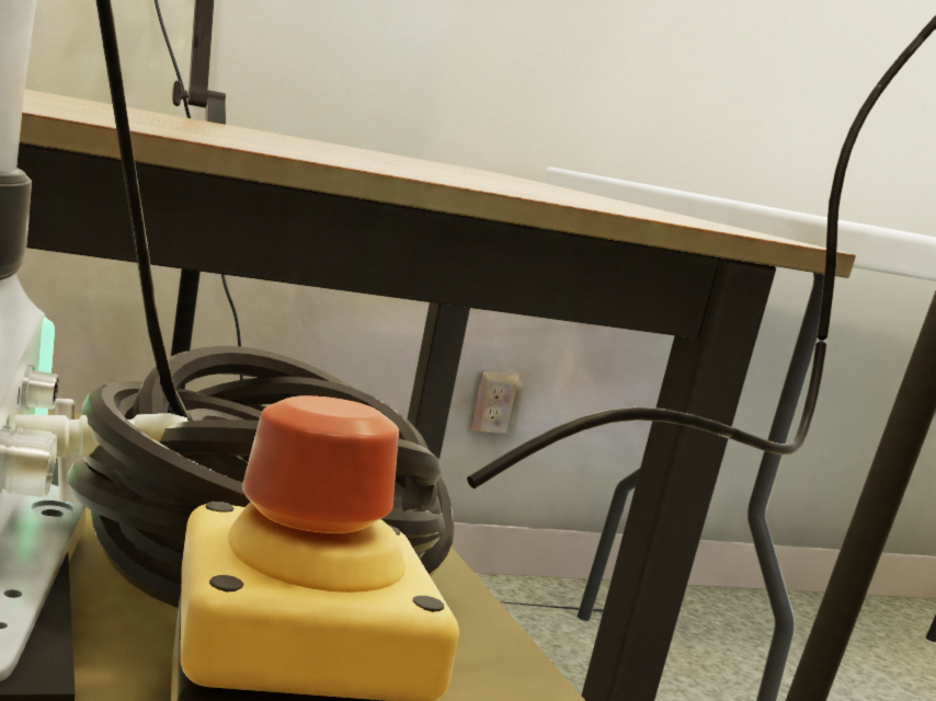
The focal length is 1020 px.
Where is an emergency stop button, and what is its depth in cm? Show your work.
Position in the image: (349, 451)
Edge pixels: (249, 458), (395, 471)
Size in the image = sqrt((395 - 249)**2 + (471 - 458)**2) = 147 px
True size ~ 4.2 cm
Distance = focal length * true size / size in the image = 1020 * 4.2 / 147 = 29.1 cm
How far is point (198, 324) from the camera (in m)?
1.689
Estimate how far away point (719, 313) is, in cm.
78.9
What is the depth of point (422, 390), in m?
1.427
